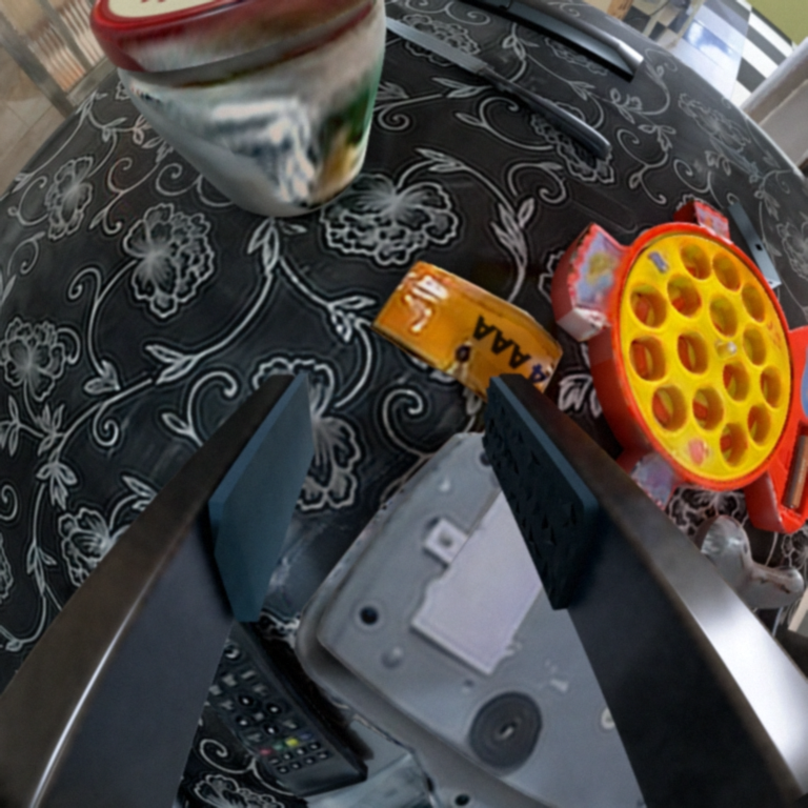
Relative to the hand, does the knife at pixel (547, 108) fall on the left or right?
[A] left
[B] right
[B] right
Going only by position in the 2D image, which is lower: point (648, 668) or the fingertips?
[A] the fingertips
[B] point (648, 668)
[B] point (648, 668)
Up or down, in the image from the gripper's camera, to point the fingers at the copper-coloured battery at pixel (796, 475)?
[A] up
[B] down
[B] down
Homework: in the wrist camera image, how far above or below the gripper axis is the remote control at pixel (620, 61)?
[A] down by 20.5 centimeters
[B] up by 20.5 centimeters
[B] up by 20.5 centimeters
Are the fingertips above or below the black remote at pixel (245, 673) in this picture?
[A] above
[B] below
[A] above
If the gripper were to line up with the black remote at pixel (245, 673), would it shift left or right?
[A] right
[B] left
[B] left
